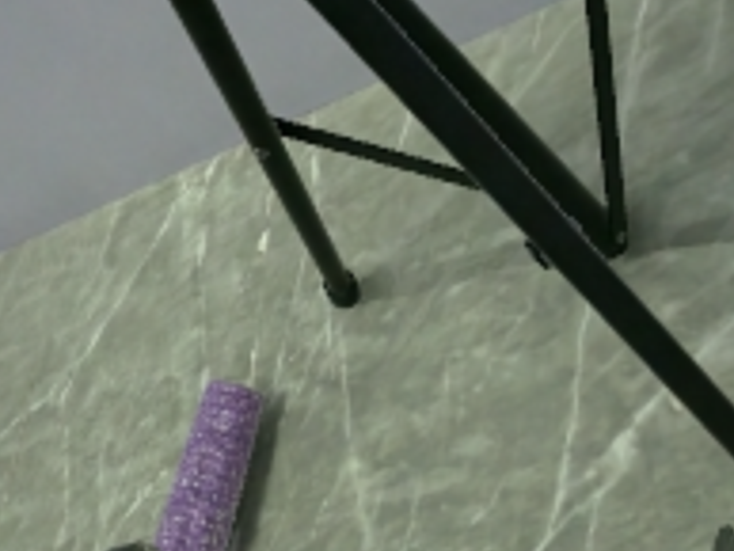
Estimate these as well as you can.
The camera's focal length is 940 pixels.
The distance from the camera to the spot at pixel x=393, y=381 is 50 centimetres.
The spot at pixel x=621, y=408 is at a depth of 40 centimetres.
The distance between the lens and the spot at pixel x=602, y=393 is 41 centimetres.
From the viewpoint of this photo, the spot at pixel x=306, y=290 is 57 centimetres away.
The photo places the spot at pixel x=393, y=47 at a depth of 25 centimetres.
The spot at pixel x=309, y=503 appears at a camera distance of 50 centimetres.
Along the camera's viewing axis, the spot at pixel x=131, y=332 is 66 centimetres out.
